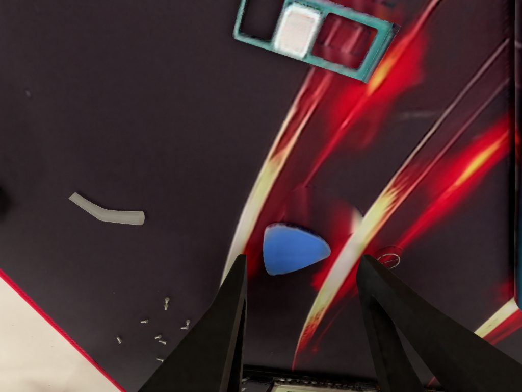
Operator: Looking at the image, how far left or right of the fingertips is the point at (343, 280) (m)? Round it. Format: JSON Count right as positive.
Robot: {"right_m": 0.02}
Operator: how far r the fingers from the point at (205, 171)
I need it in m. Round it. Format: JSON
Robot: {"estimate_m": 0.05}
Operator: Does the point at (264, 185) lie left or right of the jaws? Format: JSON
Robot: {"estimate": "left"}
